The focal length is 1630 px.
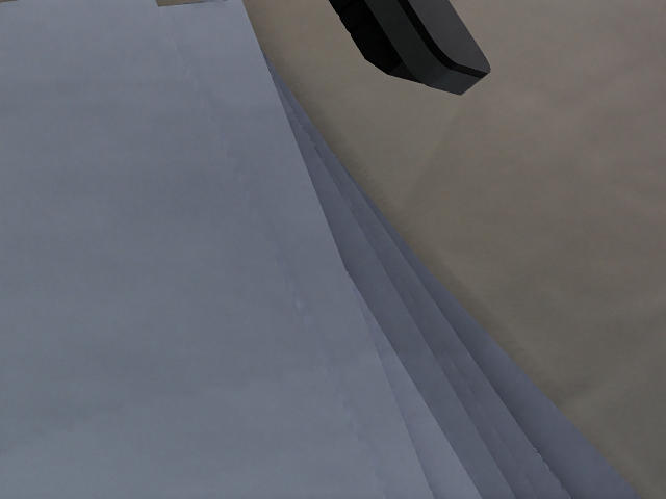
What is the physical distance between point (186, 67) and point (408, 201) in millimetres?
84

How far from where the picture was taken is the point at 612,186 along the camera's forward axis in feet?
1.579

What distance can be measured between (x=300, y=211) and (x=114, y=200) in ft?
0.166

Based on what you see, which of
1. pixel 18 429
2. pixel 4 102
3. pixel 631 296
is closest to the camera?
pixel 18 429

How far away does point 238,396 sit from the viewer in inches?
15.03

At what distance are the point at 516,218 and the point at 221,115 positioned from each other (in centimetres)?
9.2

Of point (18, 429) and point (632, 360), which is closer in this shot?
point (18, 429)

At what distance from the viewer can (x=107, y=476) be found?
360mm

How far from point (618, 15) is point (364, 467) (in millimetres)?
254

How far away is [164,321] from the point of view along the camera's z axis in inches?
15.86

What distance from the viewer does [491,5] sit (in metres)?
0.566

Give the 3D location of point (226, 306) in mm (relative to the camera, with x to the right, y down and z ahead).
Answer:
(-27, 14, 408)

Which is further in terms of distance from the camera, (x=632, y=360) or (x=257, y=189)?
(x=257, y=189)

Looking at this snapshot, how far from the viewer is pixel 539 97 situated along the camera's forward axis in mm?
520

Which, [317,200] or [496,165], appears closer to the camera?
[317,200]

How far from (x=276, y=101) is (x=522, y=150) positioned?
0.252ft

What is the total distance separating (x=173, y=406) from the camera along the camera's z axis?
14.90 inches

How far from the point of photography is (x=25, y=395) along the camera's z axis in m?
0.381

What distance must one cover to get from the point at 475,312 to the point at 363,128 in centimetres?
9.3

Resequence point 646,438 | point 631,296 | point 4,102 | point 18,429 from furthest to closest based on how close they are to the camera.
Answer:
1. point 4,102
2. point 631,296
3. point 646,438
4. point 18,429

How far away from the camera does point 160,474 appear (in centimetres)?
36.1

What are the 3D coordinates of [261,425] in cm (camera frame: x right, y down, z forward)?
(-1.6, 4.1, 37.4)

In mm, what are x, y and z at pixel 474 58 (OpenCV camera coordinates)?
(25, -34, 290)
